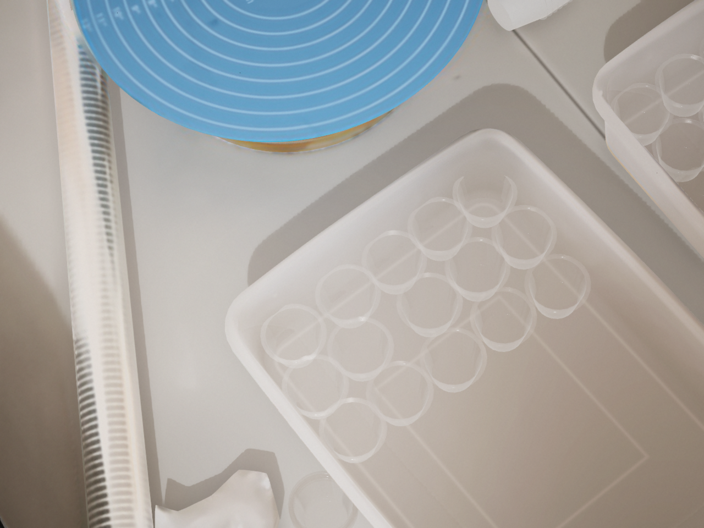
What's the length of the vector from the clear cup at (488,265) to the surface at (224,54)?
0.24 m.
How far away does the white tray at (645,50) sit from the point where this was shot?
1.41 m.
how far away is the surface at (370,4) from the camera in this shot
1.39 m.
